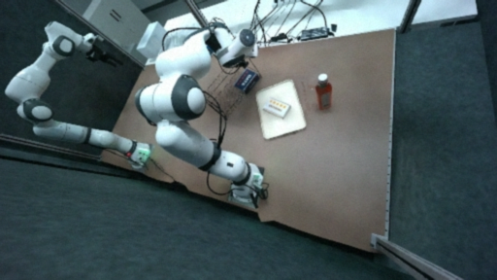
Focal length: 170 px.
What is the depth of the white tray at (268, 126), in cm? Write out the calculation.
Real size: about 26.6 cm
Edges: (259, 115), (299, 103)
Apparent size = sqrt((299 - 259)^2 + (115 - 103)^2) = 42 px
Depth = focal length * real size / apparent size = 170 * 26.6 / 42 = 107.7 cm
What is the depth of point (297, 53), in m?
1.199
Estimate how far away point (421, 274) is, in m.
0.357
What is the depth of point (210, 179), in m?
1.128
